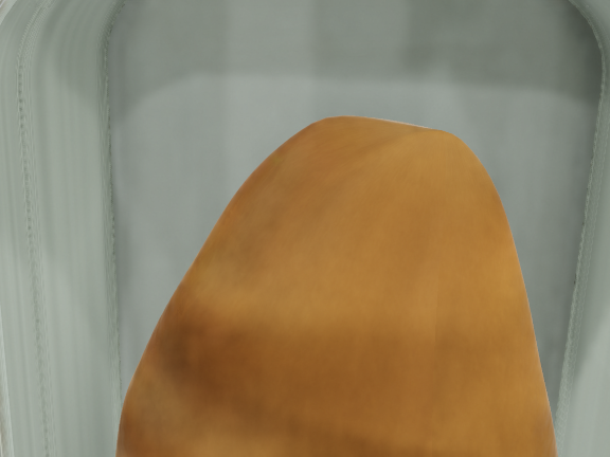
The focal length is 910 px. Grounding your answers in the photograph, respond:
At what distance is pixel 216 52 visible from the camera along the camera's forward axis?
20.1 cm

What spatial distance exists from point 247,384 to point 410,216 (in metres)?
0.029

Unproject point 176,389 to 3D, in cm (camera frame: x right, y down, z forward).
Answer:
(-1.7, 2.1, 11.9)

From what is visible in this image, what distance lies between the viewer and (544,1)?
0.193m

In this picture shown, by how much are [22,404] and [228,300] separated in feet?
0.263

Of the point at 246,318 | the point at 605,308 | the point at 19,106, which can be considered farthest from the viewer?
the point at 605,308

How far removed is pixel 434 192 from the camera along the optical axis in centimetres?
11.2

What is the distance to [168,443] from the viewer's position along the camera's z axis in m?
0.119

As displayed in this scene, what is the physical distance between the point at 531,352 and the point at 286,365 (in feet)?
0.119

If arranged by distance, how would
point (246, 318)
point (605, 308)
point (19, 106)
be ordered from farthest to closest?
1. point (605, 308)
2. point (19, 106)
3. point (246, 318)

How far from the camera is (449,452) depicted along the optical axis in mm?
121

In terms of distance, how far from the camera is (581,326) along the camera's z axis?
0.210 metres

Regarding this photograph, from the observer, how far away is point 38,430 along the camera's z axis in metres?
0.186

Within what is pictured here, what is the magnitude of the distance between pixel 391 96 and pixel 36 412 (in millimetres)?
100

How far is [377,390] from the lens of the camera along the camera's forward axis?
0.379 ft

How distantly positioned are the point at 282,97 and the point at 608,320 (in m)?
0.086

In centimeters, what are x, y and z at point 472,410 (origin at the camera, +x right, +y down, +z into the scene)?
(2.2, 2.4, 12.1)

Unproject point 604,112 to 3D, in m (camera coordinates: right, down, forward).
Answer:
(0.065, -0.025, 0.197)

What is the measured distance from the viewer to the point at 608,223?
0.195 meters

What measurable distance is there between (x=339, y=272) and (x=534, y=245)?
112mm

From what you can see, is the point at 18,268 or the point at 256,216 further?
the point at 18,268

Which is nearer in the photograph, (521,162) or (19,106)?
(19,106)
